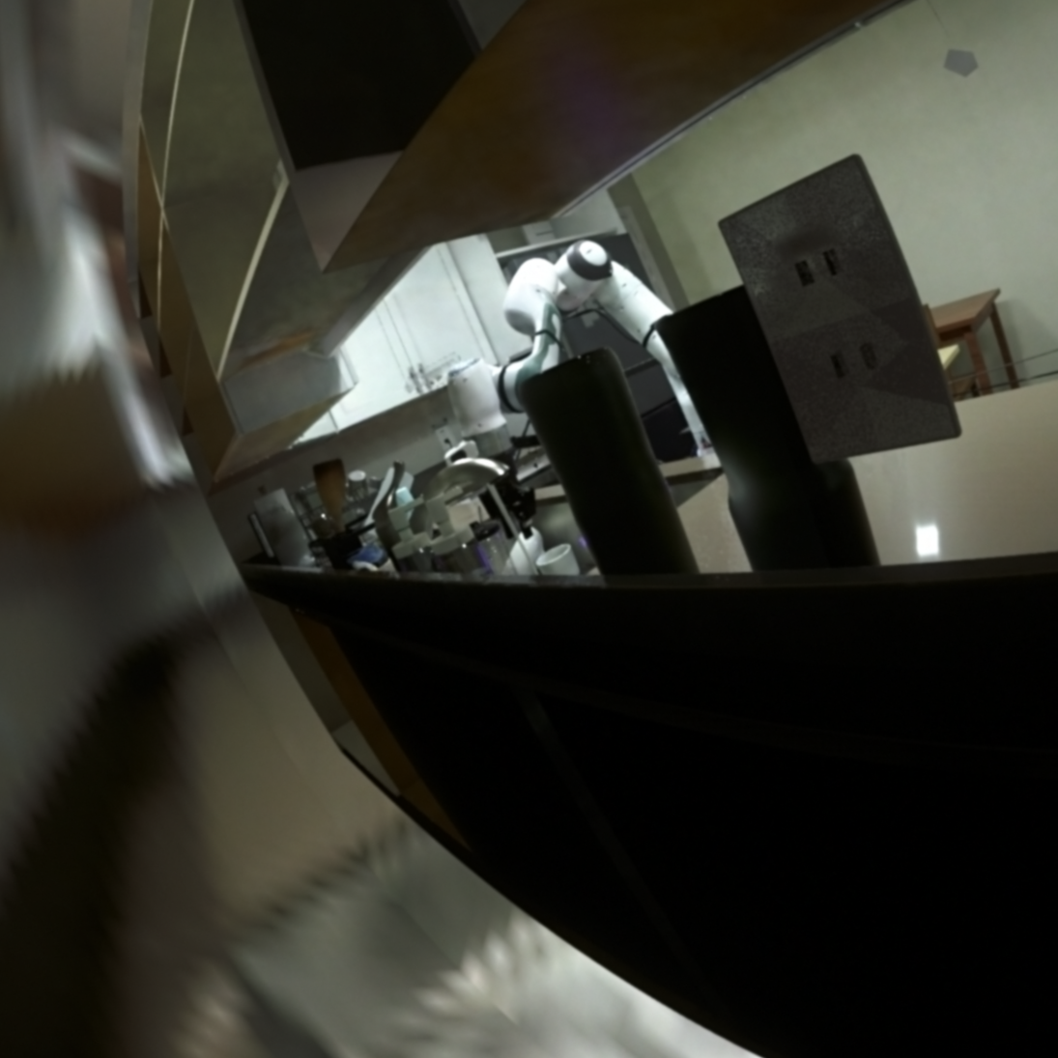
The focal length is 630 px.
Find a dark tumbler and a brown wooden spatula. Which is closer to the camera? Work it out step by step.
Dark tumbler: at (590, 405), depth ~ 53.9 cm
Brown wooden spatula: at (333, 471), depth ~ 135.6 cm
Depths: 53.9 < 135.6
Closer: dark tumbler
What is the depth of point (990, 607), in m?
0.226
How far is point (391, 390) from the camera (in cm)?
275.6
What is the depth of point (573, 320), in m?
2.968
